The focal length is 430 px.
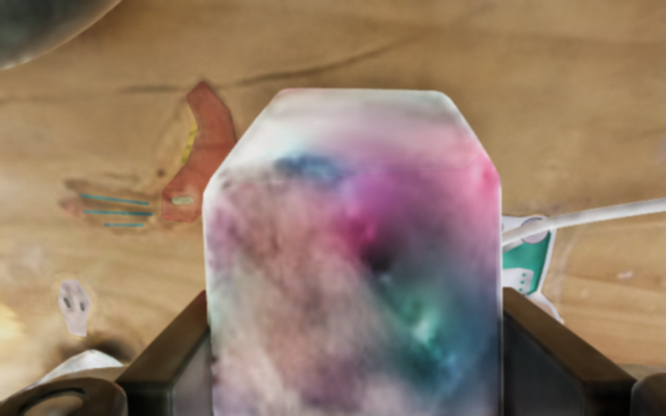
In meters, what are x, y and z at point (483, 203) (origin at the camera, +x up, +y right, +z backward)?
(0.001, 0.023, -0.065)

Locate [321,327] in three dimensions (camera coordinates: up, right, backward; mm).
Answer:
(-18, -2, -64)

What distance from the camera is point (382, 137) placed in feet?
0.234

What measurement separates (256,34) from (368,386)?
9.6 cm

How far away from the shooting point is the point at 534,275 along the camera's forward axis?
141 millimetres

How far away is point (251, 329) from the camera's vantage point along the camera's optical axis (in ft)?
0.209

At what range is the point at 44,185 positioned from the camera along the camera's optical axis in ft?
0.480

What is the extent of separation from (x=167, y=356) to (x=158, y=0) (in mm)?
102

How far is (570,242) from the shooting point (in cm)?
13.5

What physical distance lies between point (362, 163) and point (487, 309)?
0.030 metres

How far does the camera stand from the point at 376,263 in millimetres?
65

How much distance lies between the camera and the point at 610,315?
14.5 centimetres

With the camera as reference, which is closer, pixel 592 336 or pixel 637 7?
pixel 637 7

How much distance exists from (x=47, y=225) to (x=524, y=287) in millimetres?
167

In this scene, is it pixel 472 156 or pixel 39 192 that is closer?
pixel 472 156

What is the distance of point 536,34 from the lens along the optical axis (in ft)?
0.367

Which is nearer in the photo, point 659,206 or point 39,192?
point 659,206
